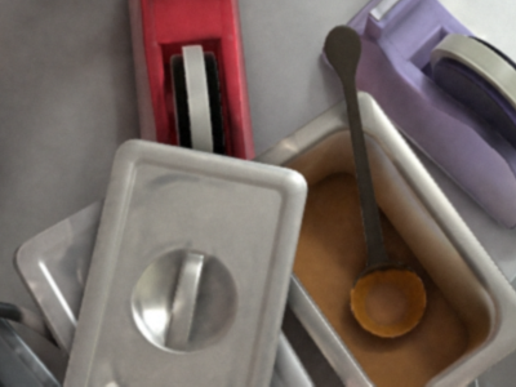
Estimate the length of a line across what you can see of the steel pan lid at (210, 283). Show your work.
Physical size ≈ 11.1 cm
Endpoints: (91, 260), (286, 299)
Size in pixels = sqrt((286 - 91)^2 + (299 - 260)^2) = 199 px
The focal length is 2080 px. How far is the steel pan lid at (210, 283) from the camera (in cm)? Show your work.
Depth = focal length * physical size / size in pixels = 2080 * 11.1 / 199 = 116.0 cm
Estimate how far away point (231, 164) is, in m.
1.188
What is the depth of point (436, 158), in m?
1.308
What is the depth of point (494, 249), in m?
1.302
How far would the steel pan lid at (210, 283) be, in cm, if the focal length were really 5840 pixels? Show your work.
Depth = focal length * physical size / size in pixels = 5840 * 11.1 / 199 = 325.7 cm
